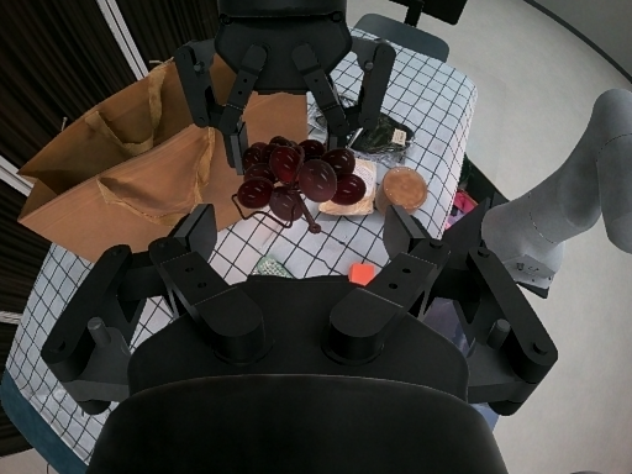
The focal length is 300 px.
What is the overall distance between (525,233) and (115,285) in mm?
564

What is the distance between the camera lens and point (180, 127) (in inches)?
16.58

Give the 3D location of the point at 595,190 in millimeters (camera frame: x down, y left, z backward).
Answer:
(-70, -423, -320)

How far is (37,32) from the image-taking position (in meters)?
0.378

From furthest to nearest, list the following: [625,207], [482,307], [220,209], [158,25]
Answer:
[158,25] > [220,209] > [625,207] > [482,307]

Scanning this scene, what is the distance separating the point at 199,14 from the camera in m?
0.824

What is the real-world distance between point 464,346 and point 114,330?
0.557 metres

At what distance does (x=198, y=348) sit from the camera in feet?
0.208

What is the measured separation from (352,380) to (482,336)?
6.4cm

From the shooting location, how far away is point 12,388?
40.3 centimetres

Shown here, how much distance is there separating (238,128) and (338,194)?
0.092 m

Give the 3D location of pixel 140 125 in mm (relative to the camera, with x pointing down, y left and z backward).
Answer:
(-160, 251, -366)

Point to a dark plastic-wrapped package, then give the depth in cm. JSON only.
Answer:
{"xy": [390, 137], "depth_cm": 58.6}

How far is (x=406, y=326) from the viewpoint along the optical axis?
0.072 m

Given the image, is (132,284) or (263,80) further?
(263,80)

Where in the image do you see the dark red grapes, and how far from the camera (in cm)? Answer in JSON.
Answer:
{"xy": [337, 183], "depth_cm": 16.7}

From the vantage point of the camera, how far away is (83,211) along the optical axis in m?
0.299

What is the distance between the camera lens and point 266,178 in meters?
0.190

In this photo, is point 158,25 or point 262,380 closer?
point 262,380
